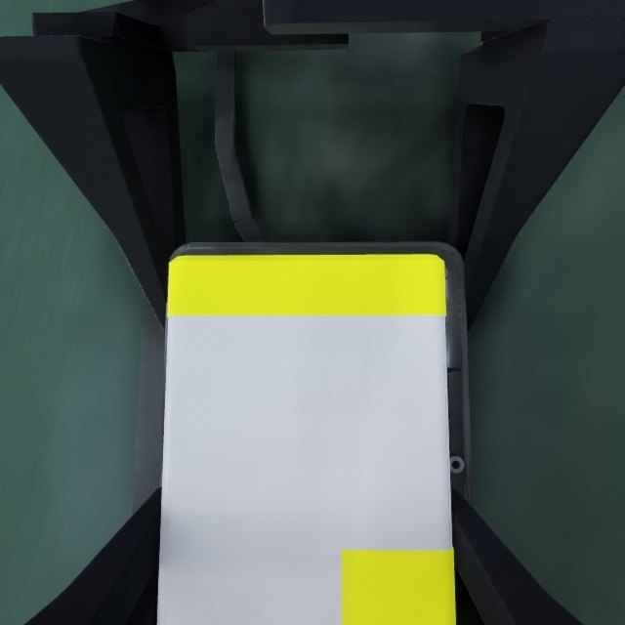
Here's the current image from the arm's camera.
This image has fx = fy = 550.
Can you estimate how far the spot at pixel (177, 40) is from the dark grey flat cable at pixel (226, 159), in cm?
3
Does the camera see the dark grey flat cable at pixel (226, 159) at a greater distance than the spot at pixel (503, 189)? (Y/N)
Y
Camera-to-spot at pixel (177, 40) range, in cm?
14
